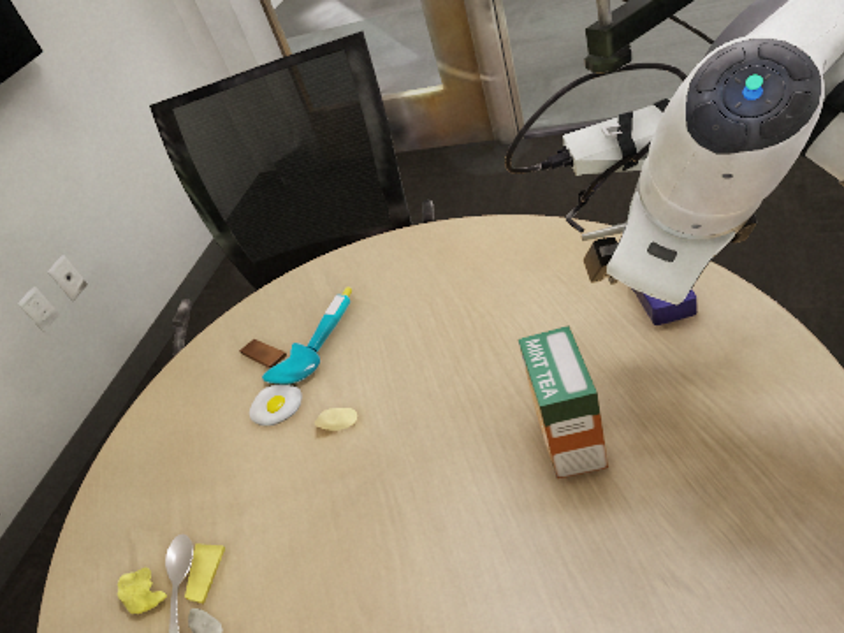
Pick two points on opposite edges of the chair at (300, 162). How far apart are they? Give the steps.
Actual size ≈ 45.6 cm
Edges: (190, 202), (390, 130)
Size in pixels = √((390 − 190)² + (202 − 130)²) = 213 px
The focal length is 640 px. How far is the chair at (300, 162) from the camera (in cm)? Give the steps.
Depth = focal length × actual size / size in pixels = 640 × 45.6 / 213 = 137.0 cm
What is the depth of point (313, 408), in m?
0.850
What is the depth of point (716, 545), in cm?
55.9
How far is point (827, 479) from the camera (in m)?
0.567
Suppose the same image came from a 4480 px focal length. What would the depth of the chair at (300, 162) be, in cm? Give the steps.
Depth = focal length × actual size / size in pixels = 4480 × 45.6 / 213 = 959.1 cm
